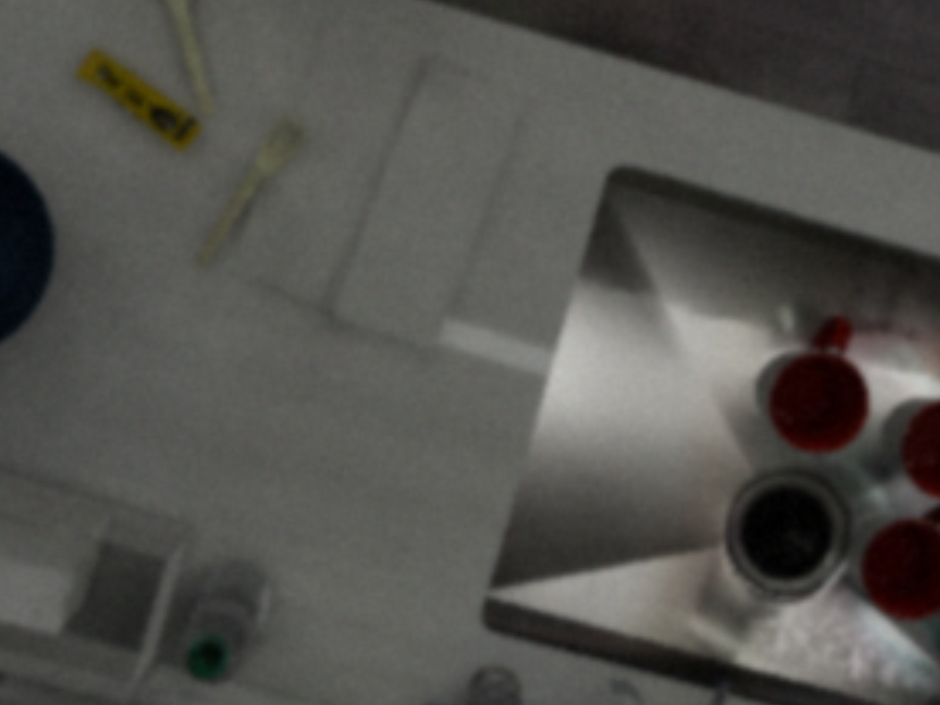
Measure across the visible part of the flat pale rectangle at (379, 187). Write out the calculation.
Actual size ≈ 23.2 cm
Endpoints: (326, 319), (431, 61)
Apparent size = sqrt((431 - 326)^2 + (319 - 61)^2) = 279 px
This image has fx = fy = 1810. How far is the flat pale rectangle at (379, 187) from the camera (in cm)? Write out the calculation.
Depth = focal length * actual size / apparent size = 1810 * 23.2 / 279 = 150.5 cm
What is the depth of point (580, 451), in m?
1.699
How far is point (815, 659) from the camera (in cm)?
172.2
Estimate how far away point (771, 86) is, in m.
2.425
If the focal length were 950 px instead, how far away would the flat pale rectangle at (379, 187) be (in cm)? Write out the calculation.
Depth = focal length * actual size / apparent size = 950 * 23.2 / 279 = 79.0 cm
